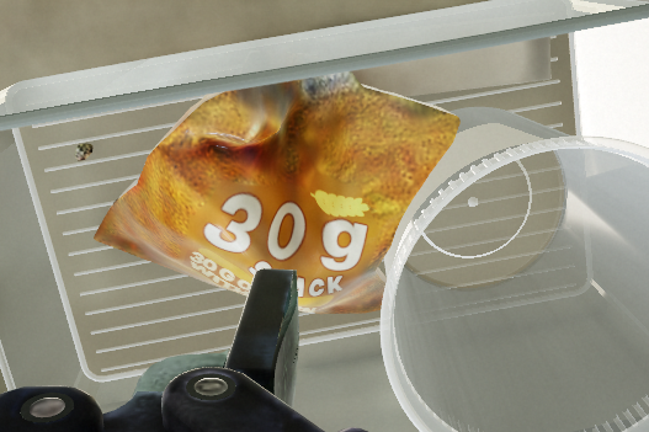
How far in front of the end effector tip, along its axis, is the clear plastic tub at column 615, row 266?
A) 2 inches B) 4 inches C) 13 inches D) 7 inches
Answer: D
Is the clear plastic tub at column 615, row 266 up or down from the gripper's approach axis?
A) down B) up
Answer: A
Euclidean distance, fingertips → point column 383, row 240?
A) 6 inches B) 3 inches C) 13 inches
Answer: A
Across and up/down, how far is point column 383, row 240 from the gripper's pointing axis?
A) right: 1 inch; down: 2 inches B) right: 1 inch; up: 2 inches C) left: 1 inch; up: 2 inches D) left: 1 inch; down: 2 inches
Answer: D
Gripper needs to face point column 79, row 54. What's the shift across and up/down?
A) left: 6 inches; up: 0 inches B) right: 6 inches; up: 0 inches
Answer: A
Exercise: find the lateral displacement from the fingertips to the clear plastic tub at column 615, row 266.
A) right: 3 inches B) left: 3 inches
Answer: A
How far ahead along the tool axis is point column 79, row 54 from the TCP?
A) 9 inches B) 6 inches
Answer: A
